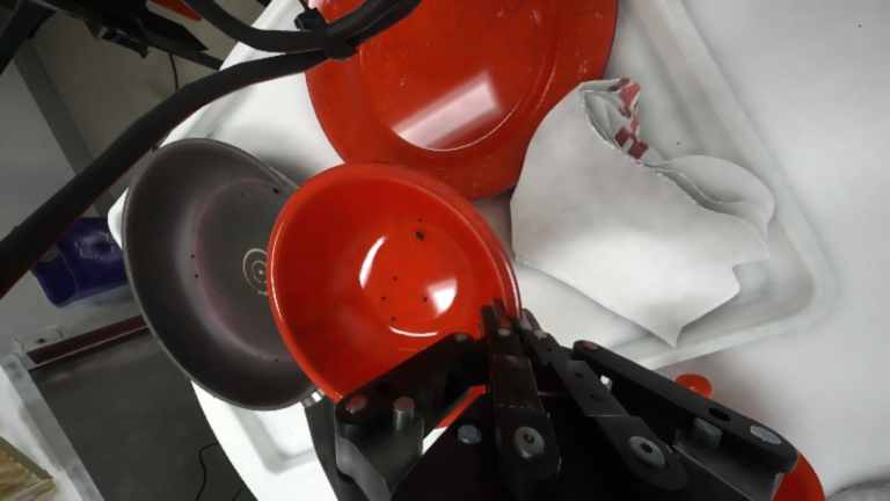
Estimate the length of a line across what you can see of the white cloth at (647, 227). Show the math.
Physical span ~ 19.1 cm
Edges: (532, 137), (734, 295)
Apparent span = sqrt((734 - 532)**2 + (295 - 137)**2) = 256 px
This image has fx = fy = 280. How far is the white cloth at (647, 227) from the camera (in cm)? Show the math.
Depth = focal length * physical span / apparent span = 280 * 19.1 / 256 = 20.9 cm
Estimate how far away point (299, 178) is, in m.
0.319
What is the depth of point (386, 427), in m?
0.079
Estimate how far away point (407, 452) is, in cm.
7.2
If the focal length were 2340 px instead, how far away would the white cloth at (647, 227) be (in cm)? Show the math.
Depth = focal length * physical span / apparent span = 2340 * 19.1 / 256 = 174.6 cm
